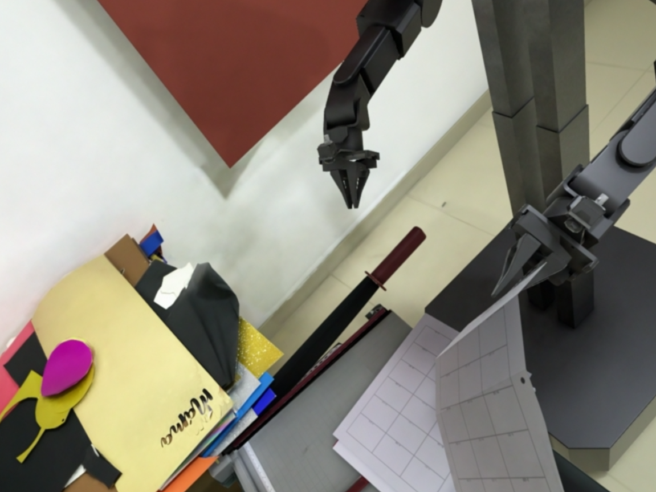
Q: Could you estimate how far the paper sheet at [497, 453] is from the camera? Round it. Don't use digits.
A: Forty-seven centimetres
Q: Along the viewing direction, how far away is the spot at [3, 417]? Round it. Don't use digits.
A: One hundred nine centimetres
Q: How far back from the lens is the black creased sheet at [212, 314]? Round it. Don't use digits.
A: Ninety-eight centimetres
Q: Estimate how far from the lens the olive yellow cutout at [58, 406] is. Round it. Don't use digits.
A: One hundred one centimetres
Q: Where along the depth axis is the spot at [190, 245], counting from the camera? Round it. Don't use digits.
A: One hundred sixty-one centimetres
Q: So which is further, the white paper cutout at [168, 291] or the pale yellow card sheet at [153, 402]?
A: The white paper cutout
Q: which one closer to camera, the spot at [310, 385] or the spot at [315, 159]?
A: The spot at [310, 385]
Q: distance camera the spot at [414, 11]
Round it. Don't use digits.
A: Ninety-five centimetres
